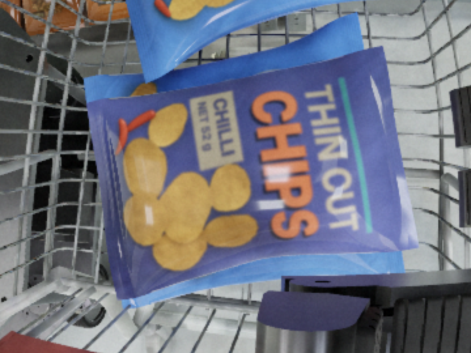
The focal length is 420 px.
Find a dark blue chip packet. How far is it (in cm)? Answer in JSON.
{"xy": [198, 173], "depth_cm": 24.9}
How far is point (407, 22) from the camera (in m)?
0.791
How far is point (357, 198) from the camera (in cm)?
22.6
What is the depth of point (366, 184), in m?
0.227
